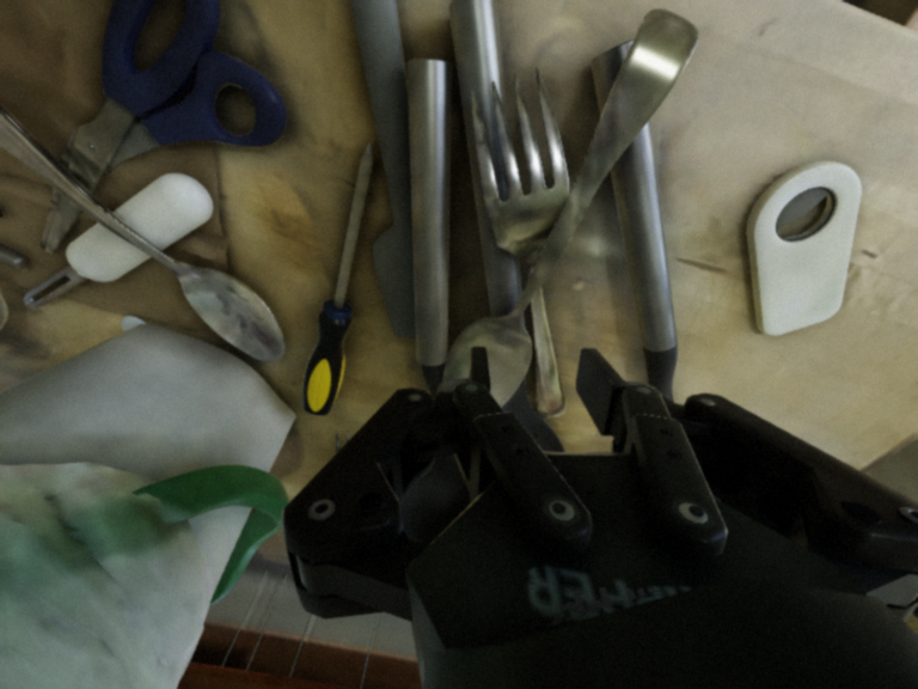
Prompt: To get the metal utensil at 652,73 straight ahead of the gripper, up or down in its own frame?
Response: up

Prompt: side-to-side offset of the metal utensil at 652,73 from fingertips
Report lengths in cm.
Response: 4.1 cm to the right

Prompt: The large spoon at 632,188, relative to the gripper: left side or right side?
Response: right

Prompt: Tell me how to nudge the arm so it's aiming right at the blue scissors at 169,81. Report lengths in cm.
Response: 17.5 cm to the left; 12.4 cm up

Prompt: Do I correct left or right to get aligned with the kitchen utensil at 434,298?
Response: left

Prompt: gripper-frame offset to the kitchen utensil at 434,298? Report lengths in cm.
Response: 4.8 cm to the left; 1.8 cm up; 5.0 cm forward

